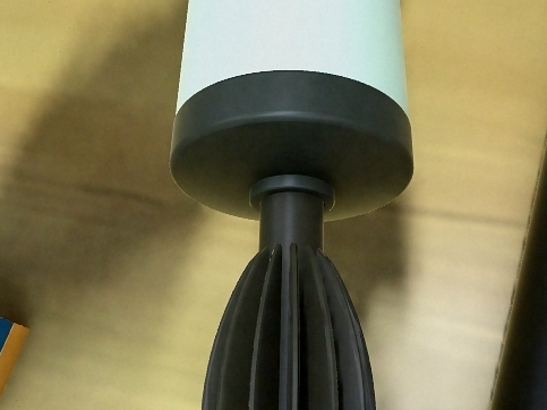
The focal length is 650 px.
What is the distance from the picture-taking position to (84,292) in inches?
9.48

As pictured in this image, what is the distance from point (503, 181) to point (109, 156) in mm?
150

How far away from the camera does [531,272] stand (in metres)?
0.175

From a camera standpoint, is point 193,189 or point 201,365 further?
point 201,365

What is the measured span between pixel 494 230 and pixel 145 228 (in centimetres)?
12.5

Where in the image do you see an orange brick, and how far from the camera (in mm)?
[15, 341], 234 mm

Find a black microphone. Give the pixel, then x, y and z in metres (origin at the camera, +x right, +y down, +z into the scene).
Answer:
[539, 401], at (0.064, 0.047, 0.155)

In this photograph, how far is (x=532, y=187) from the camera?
217 millimetres

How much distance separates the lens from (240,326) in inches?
4.48

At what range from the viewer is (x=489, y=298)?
0.677 feet

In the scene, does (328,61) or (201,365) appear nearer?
(328,61)

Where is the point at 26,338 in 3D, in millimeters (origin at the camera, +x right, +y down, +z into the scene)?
(-86, 46, 239)

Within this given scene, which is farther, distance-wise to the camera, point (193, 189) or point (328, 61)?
point (193, 189)

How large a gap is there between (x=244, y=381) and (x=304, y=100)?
4.9cm

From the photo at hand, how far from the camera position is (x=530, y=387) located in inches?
6.22

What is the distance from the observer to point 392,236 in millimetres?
222

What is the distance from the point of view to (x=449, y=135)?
232 mm

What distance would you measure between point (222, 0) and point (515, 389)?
0.382ft

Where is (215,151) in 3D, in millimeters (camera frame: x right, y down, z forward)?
(-10, -10, 121)
